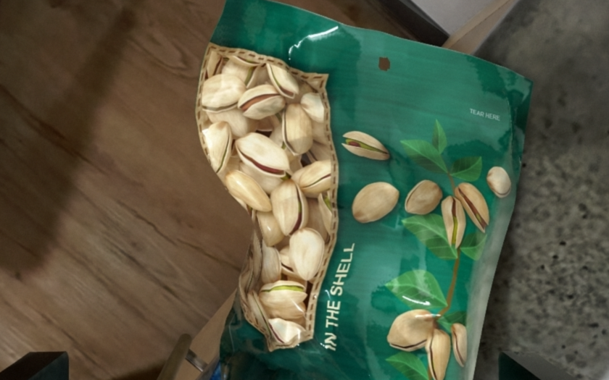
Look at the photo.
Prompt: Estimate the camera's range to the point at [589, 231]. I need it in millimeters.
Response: Maybe 307 mm.

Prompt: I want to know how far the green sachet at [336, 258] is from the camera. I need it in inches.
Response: It's roughly 9.4 in from the lens.

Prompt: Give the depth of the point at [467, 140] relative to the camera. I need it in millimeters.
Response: That's 285 mm.

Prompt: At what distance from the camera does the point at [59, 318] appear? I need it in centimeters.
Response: It's 113.5 cm away.

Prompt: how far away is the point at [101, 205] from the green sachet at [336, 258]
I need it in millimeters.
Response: ~966 mm

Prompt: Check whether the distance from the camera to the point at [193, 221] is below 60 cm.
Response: no

